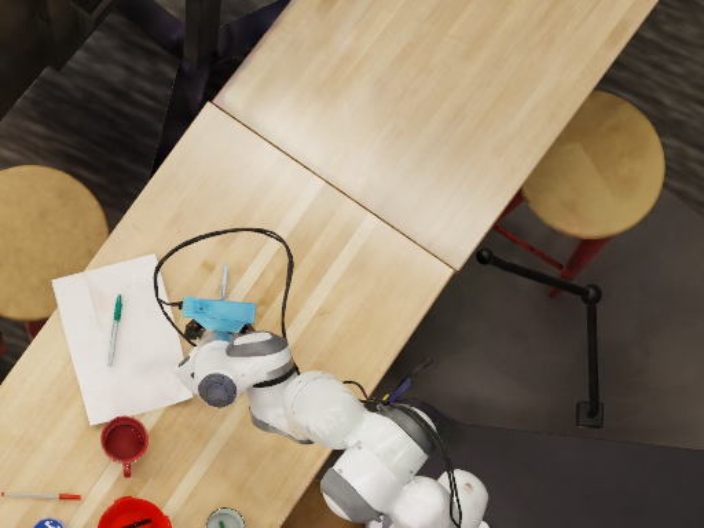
Operator: What's the dark red mug at (x=127, y=450)'s width? Roughly is fine.
Robot: I'd estimate 0.1 meters.
Operator: how far away is the dark red mug at (x=127, y=450) from the camera in this shot
Roughly is fine.
Robot: Maybe 4.0 meters.
